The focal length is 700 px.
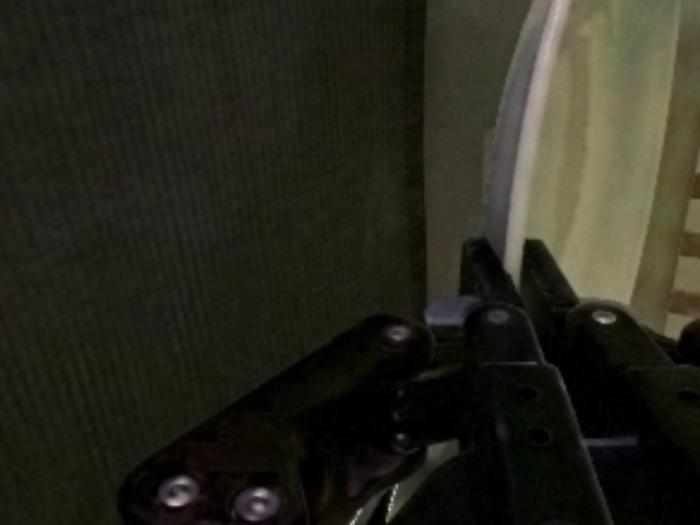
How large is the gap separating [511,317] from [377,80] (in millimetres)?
120

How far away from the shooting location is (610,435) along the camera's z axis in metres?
0.109

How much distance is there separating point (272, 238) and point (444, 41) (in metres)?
0.105

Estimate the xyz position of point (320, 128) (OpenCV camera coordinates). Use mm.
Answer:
(-9, -40, 207)

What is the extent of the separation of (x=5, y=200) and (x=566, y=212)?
6.68 inches

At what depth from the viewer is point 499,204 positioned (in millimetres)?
154

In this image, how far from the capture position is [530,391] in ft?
0.318

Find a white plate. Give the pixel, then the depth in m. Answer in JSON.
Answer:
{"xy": [578, 109], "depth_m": 0.223}

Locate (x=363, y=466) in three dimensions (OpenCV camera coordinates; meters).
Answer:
(0.003, 0.035, 0.124)

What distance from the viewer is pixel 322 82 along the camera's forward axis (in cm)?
20.3

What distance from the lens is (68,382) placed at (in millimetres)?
162

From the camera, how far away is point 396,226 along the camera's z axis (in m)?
0.250

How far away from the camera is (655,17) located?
0.268m

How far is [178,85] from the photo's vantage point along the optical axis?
0.166m
